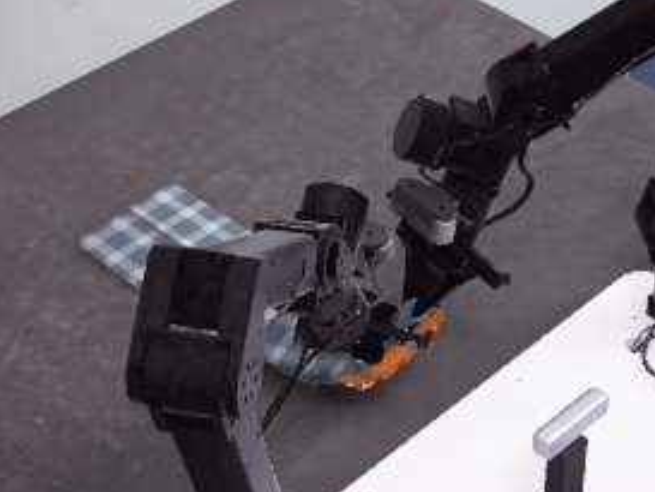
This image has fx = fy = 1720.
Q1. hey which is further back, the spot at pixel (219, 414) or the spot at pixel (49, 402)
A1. The spot at pixel (49, 402).

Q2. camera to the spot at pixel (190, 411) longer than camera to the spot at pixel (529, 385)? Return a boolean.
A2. False

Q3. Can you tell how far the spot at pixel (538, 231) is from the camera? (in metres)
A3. Approx. 1.95 meters.

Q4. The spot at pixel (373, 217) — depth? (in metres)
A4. Approx. 1.98 meters.

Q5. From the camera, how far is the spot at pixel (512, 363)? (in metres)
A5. Approx. 1.78 meters.

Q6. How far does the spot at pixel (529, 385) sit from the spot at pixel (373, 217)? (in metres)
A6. Approx. 0.32 meters.

